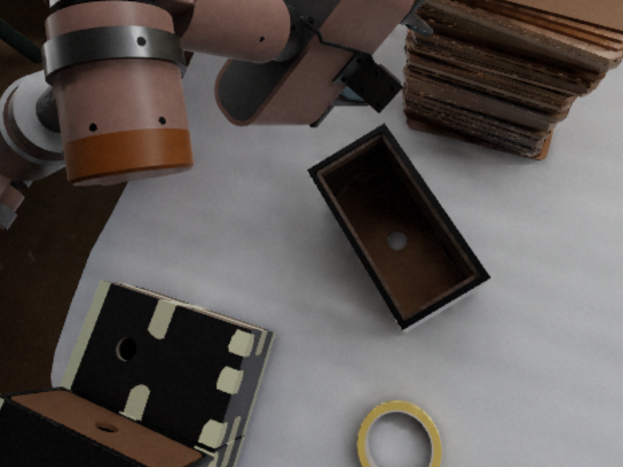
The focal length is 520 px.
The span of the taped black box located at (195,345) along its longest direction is 0.23 m.
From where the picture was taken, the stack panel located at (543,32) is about 0.46 m away.
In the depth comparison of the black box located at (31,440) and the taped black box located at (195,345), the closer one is the black box.
